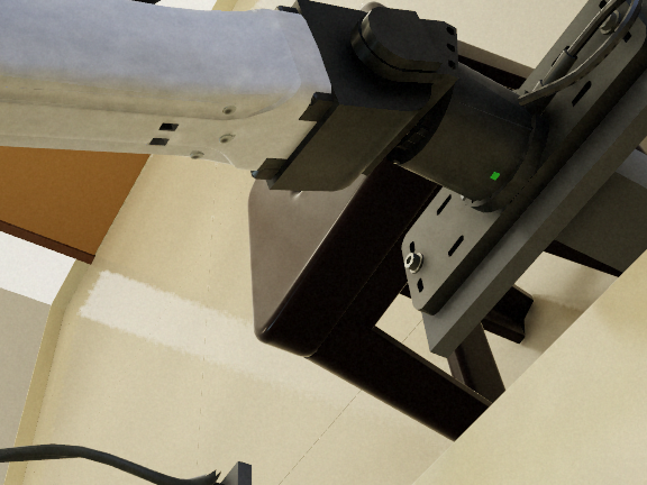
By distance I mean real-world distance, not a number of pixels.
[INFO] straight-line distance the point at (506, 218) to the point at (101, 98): 22.8 centimeters
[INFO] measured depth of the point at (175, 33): 36.9 centimeters
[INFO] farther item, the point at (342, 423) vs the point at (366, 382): the point at (342, 423)
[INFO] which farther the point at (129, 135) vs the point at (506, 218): the point at (506, 218)
